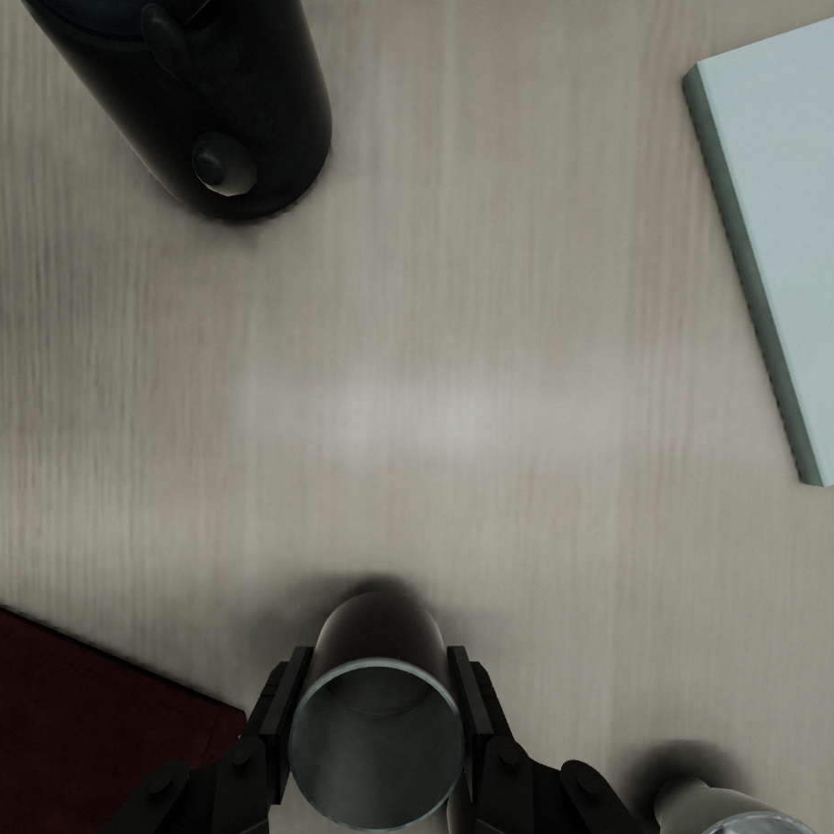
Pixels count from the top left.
**Question:** State whether the brown folded cloth seen at (233, 718) appears left or right of the gripper.
**Answer:** Left

**Question:** Forward gap along the approach axis between gripper tips and the brown folded cloth seen at (233, 718) in centimetres?
**Answer:** 2.4 centimeters

**Question:** Quick one: in the hand's frame, is the brown folded cloth seen at (233, 718) up or down from the tool line, and how far in centimetres?
**Answer:** 4.7 centimeters down

